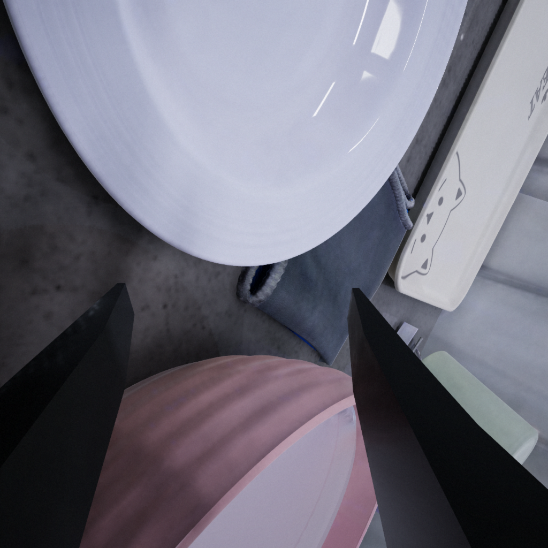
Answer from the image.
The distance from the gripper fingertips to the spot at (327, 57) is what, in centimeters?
16.4 cm.
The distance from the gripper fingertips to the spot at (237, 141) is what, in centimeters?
10.6 cm.
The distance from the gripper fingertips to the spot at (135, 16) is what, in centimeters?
9.5 cm.
